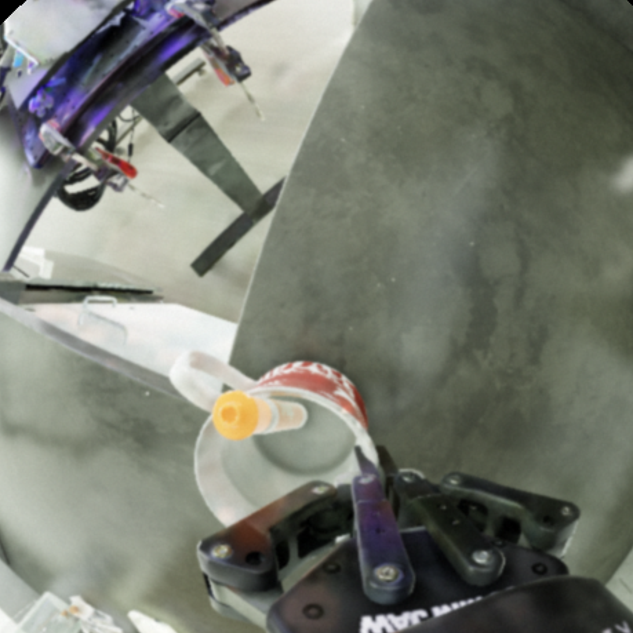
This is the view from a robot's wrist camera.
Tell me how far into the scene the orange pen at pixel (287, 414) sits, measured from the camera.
Estimated at 0.16 m.
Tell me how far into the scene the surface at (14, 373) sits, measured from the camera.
Estimated at 0.27 m.
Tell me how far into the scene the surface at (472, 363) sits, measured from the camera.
Estimated at 0.23 m.
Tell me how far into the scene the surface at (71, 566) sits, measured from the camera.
Estimated at 0.27 m.
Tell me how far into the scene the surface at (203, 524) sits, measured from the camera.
Estimated at 0.25 m.
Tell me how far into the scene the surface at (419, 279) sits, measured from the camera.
Estimated at 0.23 m.
